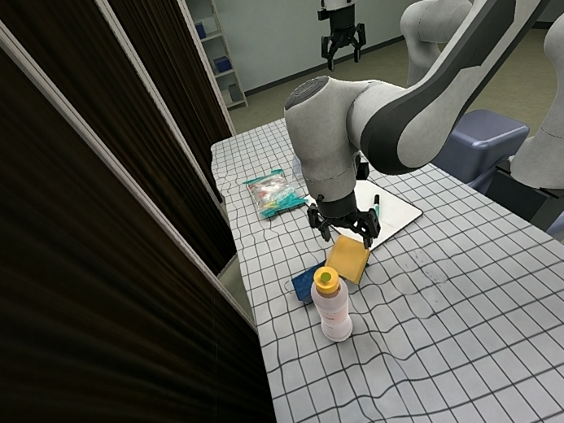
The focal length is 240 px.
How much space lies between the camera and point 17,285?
0.229m

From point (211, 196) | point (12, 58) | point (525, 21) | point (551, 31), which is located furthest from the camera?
point (211, 196)

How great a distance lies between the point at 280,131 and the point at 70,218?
1.052 metres

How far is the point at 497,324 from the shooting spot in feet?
1.502

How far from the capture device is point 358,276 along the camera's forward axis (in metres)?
0.524

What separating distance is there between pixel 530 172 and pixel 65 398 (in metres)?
1.026

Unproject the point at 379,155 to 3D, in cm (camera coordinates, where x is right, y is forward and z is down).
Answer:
(11.9, 28.7, -6.8)

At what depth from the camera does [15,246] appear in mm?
236

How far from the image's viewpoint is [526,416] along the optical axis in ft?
1.209

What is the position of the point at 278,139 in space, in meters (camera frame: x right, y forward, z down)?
(-0.015, 1.172, -0.355)

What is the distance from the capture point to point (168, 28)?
1332 millimetres

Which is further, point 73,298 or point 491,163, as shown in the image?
point 491,163

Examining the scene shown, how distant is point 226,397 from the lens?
1.890 ft

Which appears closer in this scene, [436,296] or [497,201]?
[436,296]

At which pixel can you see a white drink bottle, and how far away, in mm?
[331, 304], 383 mm

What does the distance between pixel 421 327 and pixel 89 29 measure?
1.186 meters

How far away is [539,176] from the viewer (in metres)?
0.632

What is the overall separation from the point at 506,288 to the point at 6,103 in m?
0.860
